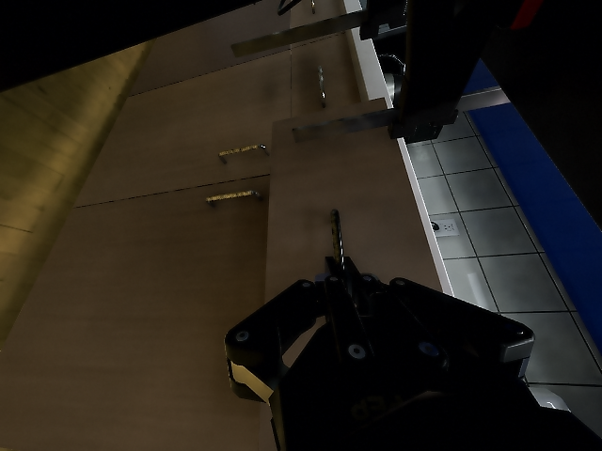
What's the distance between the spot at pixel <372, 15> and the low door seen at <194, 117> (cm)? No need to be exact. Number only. 47
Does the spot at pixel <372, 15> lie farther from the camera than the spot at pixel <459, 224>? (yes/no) no
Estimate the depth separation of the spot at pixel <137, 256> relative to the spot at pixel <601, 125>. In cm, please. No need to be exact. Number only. 28
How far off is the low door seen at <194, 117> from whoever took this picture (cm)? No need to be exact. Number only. 53
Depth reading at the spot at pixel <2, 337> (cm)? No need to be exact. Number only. 42
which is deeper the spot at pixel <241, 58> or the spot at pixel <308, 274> spot at pixel <241, 58>
